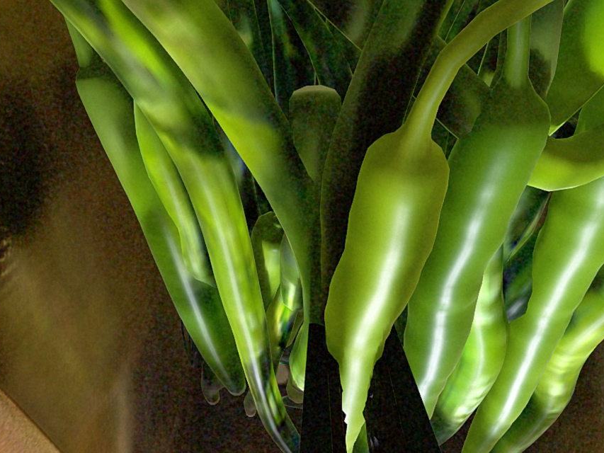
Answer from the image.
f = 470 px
Prompt: Please identify which of the point at (292, 434) and the point at (326, 433) is nearest the camera.
Response: The point at (326, 433).

Prompt: I'd like the distance from the camera to the green pepper at pixel (91, 20). Measure in cm.
Response: 7.3 cm.

Prompt: Need depth of the point at (351, 400) from the camera. Measure in cm.
Response: 10.6 cm.

